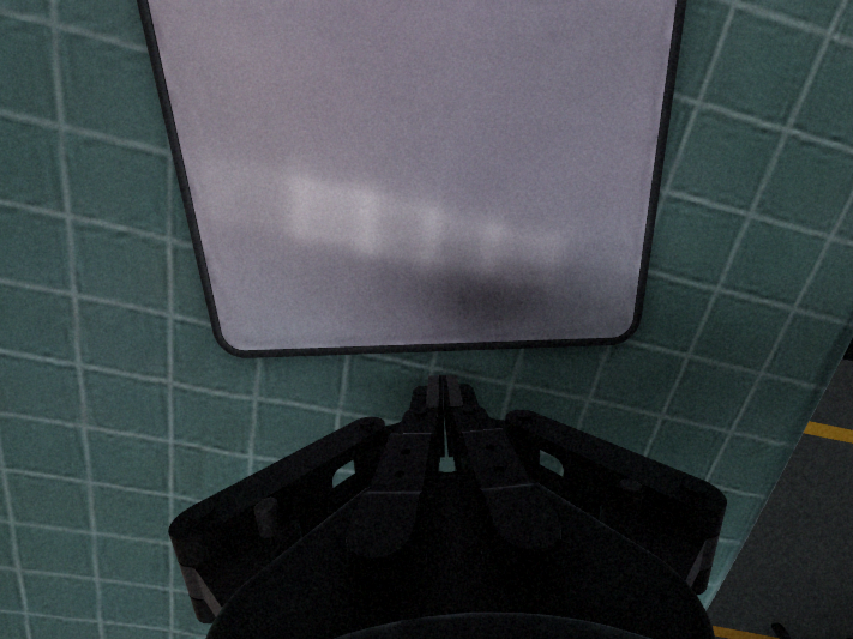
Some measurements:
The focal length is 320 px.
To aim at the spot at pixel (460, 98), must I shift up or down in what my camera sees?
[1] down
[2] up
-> [2] up
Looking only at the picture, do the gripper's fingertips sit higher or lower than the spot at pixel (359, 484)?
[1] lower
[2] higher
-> [2] higher
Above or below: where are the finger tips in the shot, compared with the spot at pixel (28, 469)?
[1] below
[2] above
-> [2] above
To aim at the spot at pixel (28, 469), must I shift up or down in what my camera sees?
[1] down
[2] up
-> [1] down
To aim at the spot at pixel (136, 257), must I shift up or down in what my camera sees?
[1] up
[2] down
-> [1] up
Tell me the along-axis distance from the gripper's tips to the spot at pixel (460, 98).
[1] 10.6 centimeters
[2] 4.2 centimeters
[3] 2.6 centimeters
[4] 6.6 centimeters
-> [3] 2.6 centimeters
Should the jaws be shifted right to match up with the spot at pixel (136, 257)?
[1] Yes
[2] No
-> [2] No
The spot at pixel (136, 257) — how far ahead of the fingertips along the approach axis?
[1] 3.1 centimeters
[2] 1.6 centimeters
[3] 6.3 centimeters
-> [1] 3.1 centimeters
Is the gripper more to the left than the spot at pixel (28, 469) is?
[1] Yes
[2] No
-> [2] No
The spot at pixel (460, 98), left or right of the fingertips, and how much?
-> right 0.8 centimeters
